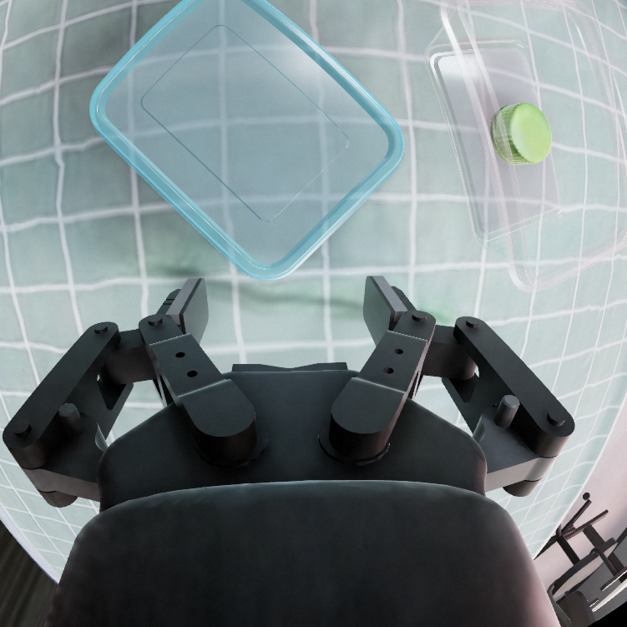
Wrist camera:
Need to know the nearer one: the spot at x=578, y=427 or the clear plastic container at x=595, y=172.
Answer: The clear plastic container at x=595, y=172
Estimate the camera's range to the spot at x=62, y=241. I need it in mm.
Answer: 151 millimeters
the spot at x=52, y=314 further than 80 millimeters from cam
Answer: Yes
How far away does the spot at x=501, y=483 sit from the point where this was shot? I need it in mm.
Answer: 70 millimeters
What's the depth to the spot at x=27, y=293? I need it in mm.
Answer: 158 millimeters
